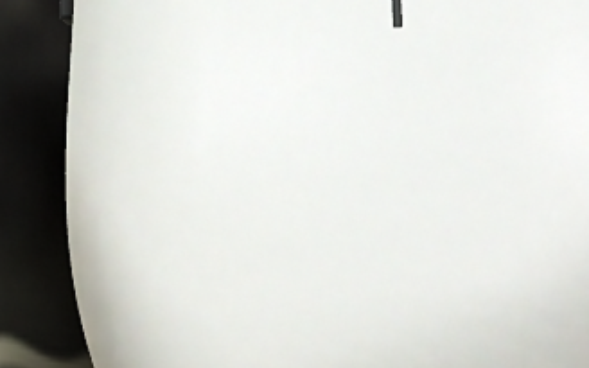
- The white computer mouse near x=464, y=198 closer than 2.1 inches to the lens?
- no
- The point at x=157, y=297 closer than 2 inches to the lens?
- no
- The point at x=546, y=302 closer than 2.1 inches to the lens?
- no
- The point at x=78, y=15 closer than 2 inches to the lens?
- no
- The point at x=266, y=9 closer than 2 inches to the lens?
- no
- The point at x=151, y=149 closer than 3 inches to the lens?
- no
